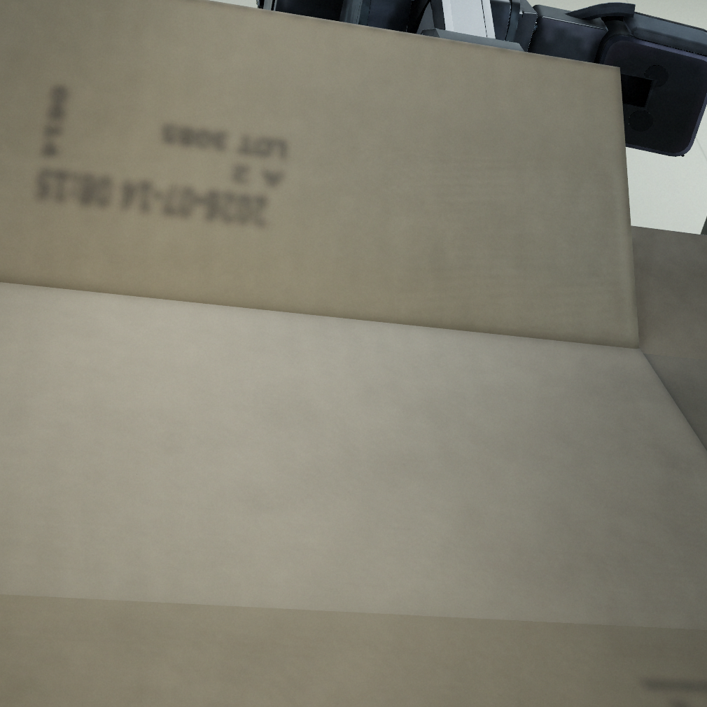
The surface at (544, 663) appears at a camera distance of 19.4 cm.
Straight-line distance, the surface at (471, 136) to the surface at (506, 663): 14.7 cm.
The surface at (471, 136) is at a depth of 30.1 cm.
